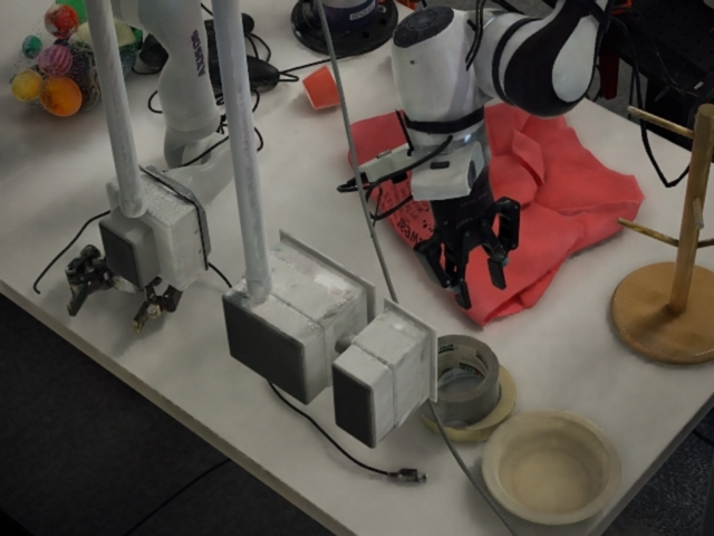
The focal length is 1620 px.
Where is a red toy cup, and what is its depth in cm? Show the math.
Location: (326, 95)
Endpoints: (313, 72), (329, 105)
Span in pixels = √((329 - 313)² + (105 - 72)²) = 37 px
Actual span ≈ 5.3 cm
Depth = focal length · actual span / span in pixels = 1620 · 5.3 / 37 = 232.1 cm
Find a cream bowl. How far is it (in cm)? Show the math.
Location: (562, 460)
Endpoints: (481, 466), (621, 466)
Span in pixels = 621 - 481 = 140 px
Actual span ≈ 15.9 cm
Depth = focal length · actual span / span in pixels = 1620 · 15.9 / 140 = 184.0 cm
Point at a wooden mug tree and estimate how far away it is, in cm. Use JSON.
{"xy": [673, 304], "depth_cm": 202.0}
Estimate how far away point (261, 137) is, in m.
2.275
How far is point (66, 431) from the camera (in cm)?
287.4
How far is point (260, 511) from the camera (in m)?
2.744
